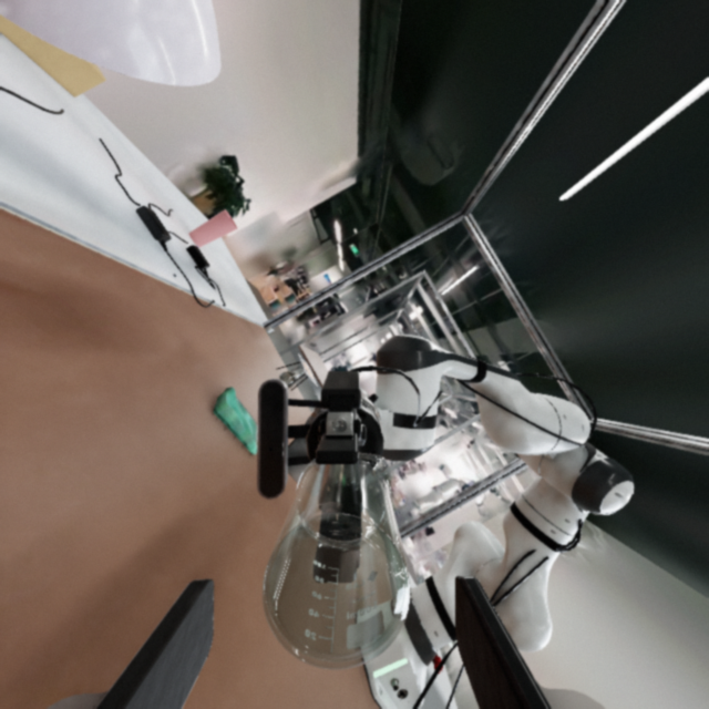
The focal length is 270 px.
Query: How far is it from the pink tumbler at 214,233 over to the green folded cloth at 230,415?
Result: 32.0 inches
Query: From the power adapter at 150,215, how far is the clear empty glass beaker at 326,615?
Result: 37.2 inches
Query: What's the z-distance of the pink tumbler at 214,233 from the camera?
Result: 41.3 inches
